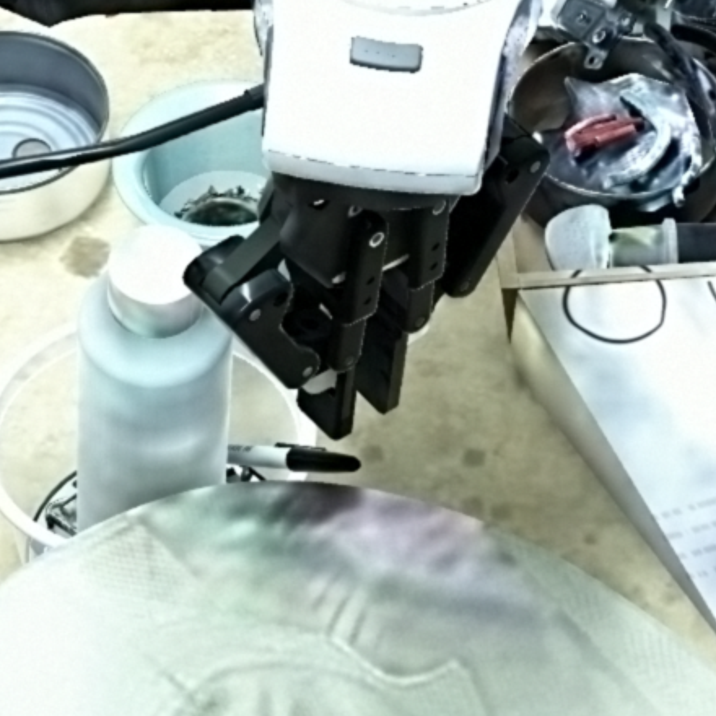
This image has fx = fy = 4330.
the spot at (230, 321) z-depth = 1.3 meters.
the spot at (285, 41) camera distance = 1.2 meters.
distance from camera to the spot at (681, 700) = 1.4 meters.
distance camera to the spot at (433, 433) = 1.6 meters.
depth at the spot at (611, 674) = 1.4 meters.
depth at the spot at (705, 508) = 1.6 meters.
